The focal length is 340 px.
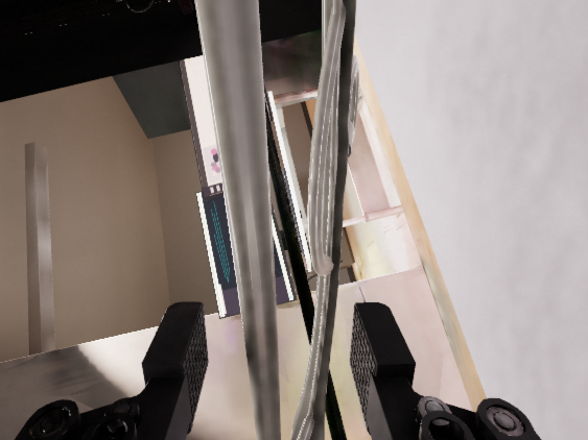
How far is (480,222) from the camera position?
0.776 ft

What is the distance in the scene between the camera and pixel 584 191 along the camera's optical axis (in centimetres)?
15.0

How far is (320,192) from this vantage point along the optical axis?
117 mm

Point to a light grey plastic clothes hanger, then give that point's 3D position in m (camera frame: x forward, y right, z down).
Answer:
(230,96), at (0.043, -0.008, -0.016)

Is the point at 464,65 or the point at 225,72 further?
the point at 464,65

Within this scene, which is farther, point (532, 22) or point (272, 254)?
point (532, 22)

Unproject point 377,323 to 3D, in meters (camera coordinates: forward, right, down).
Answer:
(0.077, 0.018, 0.022)

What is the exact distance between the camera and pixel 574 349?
186mm

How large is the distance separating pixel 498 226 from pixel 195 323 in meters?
0.205

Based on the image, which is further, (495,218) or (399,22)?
(399,22)

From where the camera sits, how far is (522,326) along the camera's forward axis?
225 mm

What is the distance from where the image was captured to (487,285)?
0.253 m

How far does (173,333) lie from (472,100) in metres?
0.210

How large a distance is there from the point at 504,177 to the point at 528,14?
0.085m

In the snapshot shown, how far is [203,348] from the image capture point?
0.272 feet

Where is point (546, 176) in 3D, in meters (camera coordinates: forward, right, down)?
(0.168, 0.120, -0.021)

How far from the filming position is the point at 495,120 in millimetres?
191

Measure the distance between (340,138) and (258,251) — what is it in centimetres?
9.8
